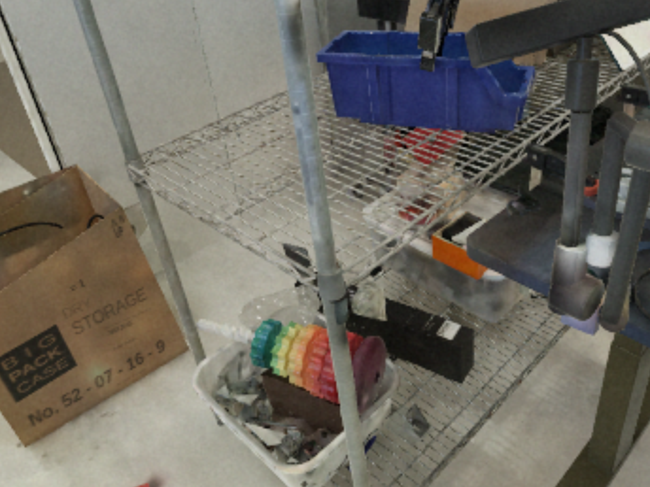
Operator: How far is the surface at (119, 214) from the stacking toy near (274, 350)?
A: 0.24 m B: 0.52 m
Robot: B
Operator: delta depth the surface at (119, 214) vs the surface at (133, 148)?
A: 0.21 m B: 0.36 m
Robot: B
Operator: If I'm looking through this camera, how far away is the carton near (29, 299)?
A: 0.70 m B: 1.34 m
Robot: B
